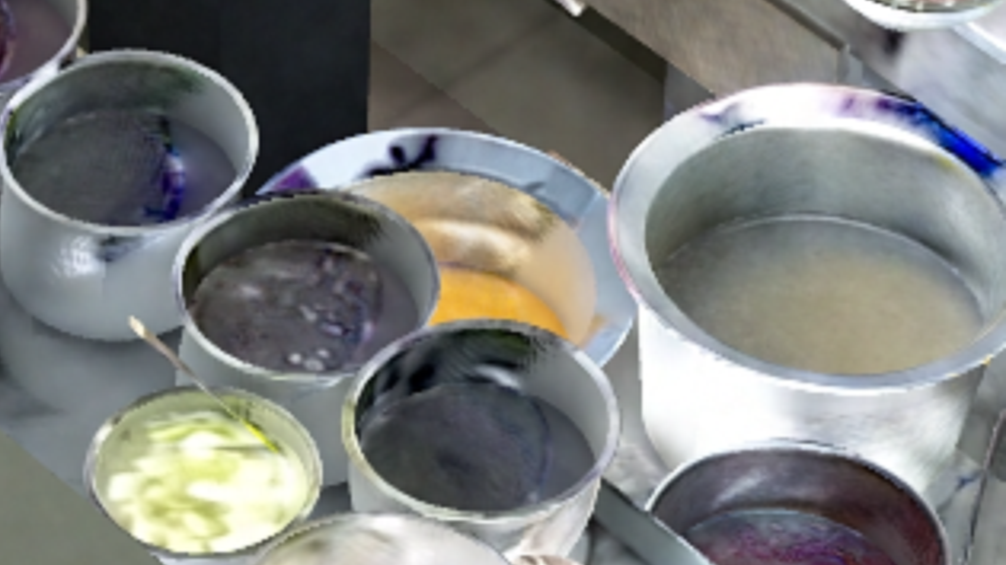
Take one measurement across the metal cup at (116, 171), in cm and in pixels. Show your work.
True span ≈ 18.7 cm
Edges: (63, 331), (156, 51)
Span in the image = sqrt((156 - 63)^2 + (331 - 51)^2) = 295 px
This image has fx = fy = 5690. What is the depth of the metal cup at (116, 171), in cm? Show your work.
Distance from the camera = focal length * true span / span in the image = 5690 * 18.7 / 295 = 360.7 cm
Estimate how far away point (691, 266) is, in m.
3.839
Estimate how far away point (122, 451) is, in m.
3.355
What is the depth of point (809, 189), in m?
3.866
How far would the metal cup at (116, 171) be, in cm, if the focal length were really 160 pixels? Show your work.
Distance from the camera = focal length * true span / span in the image = 160 * 18.7 / 295 = 10.1 cm
